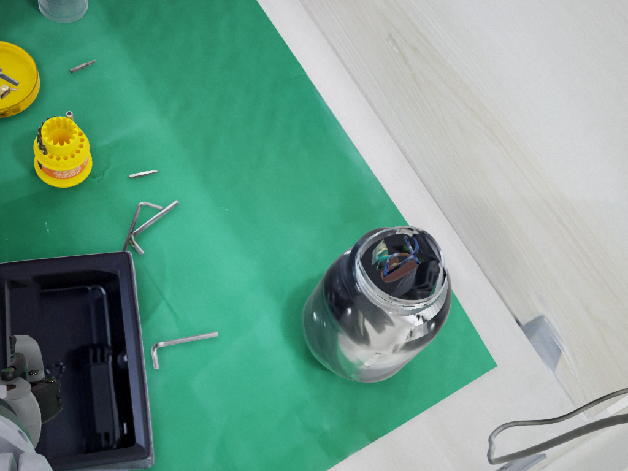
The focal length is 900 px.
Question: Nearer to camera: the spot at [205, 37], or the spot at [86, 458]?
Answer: the spot at [86, 458]

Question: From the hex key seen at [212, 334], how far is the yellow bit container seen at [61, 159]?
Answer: about 20.4 cm

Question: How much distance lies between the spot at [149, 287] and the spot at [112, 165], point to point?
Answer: about 12.9 cm

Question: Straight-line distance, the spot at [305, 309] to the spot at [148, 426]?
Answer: about 17.2 cm

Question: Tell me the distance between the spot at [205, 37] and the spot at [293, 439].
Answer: about 42.2 cm

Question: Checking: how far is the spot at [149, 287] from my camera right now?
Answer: about 80.1 cm

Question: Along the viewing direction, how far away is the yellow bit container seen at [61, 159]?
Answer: about 79.3 cm

